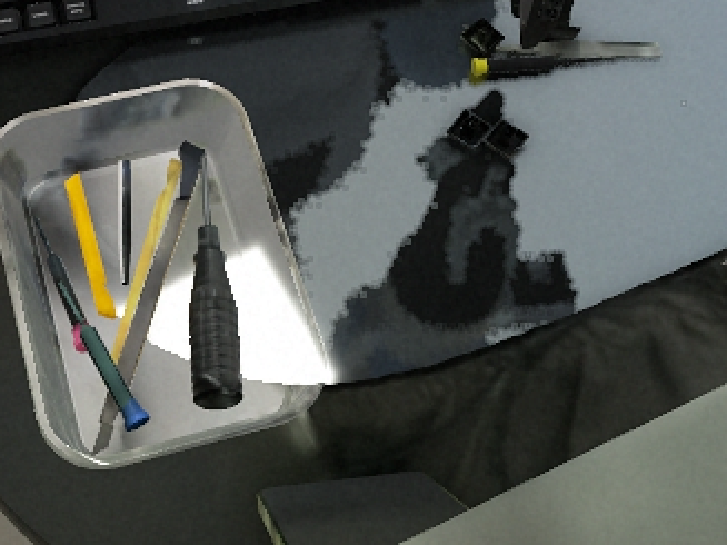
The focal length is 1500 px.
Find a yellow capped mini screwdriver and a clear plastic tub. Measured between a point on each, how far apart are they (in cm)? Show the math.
Yellow capped mini screwdriver: at (523, 63), depth ~ 75.5 cm
Clear plastic tub: at (279, 372), depth ~ 65.5 cm
Offset across the image ~ 18.5 cm
Depth offset = 75.5 - 65.5 = 10.0 cm
Straight-line distance = sqrt(offset across the image**2 + depth offset**2) = sqrt(18.5**2 + 10.0**2) = 21.0 cm
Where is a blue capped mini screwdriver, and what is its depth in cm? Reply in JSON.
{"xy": [101, 357], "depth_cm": 64.1}
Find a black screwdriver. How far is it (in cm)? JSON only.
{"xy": [216, 350], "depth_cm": 63.7}
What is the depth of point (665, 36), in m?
0.78
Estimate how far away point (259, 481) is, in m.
0.63
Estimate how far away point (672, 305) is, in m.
0.69
